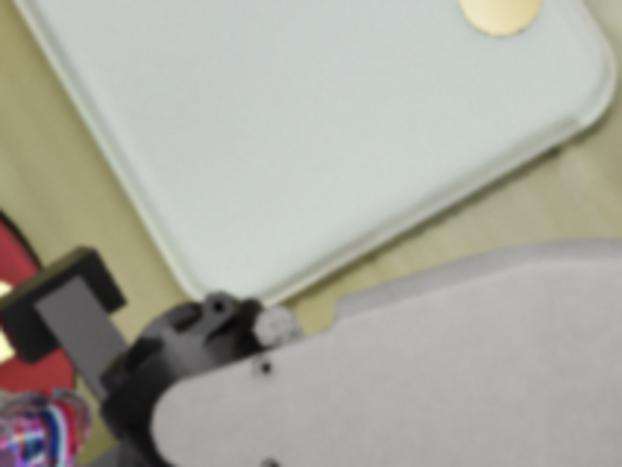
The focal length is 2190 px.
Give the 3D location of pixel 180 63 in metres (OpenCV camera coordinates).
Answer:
(-0.060, -0.079, 1.015)

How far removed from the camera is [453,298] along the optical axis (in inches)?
25.02

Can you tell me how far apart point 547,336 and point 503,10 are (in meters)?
0.405

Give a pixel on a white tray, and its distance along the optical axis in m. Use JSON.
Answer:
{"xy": [212, 48], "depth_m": 1.016}

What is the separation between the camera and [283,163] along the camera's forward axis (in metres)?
1.004

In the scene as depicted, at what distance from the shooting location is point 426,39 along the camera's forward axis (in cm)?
101.4

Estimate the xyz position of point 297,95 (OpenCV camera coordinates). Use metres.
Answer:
(-0.006, -0.064, 1.010)

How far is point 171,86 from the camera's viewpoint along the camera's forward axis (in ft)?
3.322

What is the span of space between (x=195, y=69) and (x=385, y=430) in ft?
1.340

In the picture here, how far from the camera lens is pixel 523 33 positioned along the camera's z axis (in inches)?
39.91

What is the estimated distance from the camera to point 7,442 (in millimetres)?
887

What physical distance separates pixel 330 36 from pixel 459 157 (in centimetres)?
8.3

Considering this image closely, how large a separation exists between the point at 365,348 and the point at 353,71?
38.9 cm

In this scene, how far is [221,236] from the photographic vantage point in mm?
998

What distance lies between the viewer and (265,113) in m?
1.009
